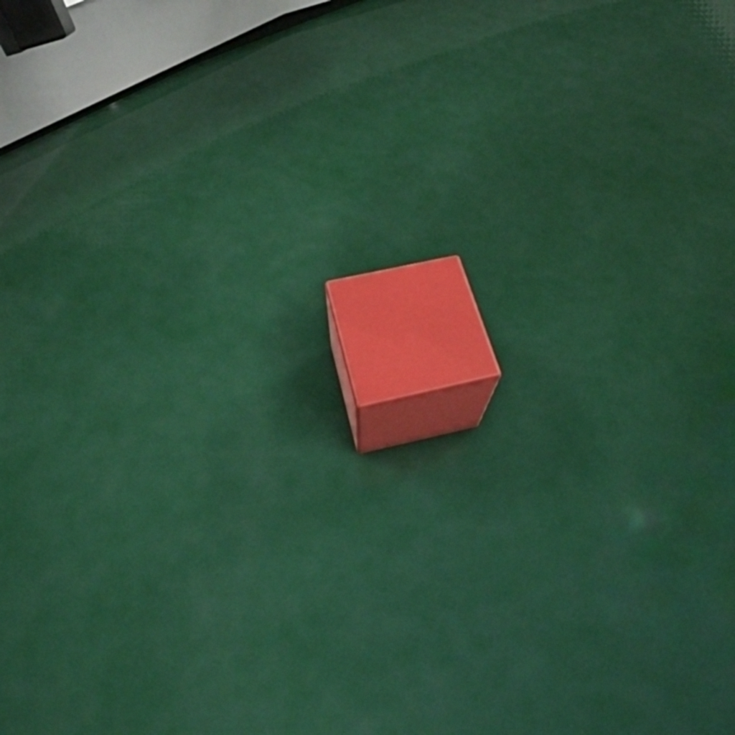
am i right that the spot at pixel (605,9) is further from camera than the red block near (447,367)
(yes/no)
yes
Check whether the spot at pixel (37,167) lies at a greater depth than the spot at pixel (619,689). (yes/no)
yes
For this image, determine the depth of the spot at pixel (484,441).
0.184m
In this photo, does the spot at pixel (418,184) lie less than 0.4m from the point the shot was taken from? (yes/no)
yes
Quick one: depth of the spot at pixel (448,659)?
0.160m
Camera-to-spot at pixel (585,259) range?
0.210m
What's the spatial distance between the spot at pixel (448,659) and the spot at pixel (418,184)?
0.148m
